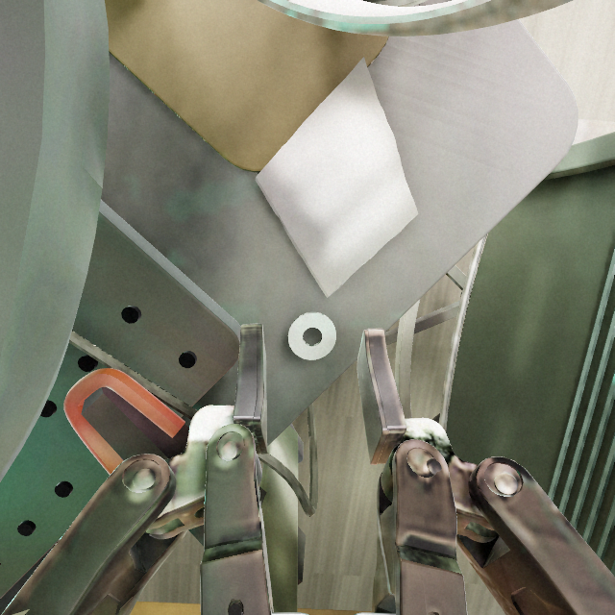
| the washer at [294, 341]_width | 19mm |
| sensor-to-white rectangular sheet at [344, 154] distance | 129mm |
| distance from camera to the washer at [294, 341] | 143mm |
